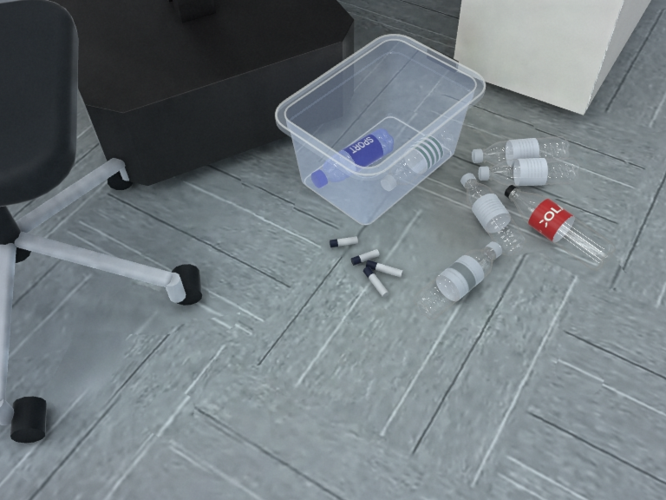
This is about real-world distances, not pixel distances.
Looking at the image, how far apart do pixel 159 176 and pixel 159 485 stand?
670 millimetres

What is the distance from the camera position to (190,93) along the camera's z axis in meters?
1.383

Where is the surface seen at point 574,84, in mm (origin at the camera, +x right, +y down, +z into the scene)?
(547, -374, 1566)

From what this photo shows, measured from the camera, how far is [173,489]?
44.51 inches

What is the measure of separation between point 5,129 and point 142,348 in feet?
1.666

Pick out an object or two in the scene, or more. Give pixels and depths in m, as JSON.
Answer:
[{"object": "white label bottle", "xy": [500, 229], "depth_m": 1.386}, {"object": "red label bottle", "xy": [558, 222], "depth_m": 1.382}, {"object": "clear plastic bin", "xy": [372, 95], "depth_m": 1.591}]

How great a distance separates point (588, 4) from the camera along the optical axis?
1.419 metres

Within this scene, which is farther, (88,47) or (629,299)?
(88,47)

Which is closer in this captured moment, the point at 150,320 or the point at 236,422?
the point at 236,422

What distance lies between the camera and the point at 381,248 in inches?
56.30

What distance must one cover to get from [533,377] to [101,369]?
793 millimetres

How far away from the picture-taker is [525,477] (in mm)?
1131

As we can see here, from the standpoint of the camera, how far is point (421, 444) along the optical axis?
117.0cm

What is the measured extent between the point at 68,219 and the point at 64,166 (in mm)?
603

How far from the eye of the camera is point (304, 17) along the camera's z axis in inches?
60.10

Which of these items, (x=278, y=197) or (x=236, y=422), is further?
(x=278, y=197)

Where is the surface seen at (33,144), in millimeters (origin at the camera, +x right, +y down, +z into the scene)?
(-404, -142, 921)

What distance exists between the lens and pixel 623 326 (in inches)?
51.29
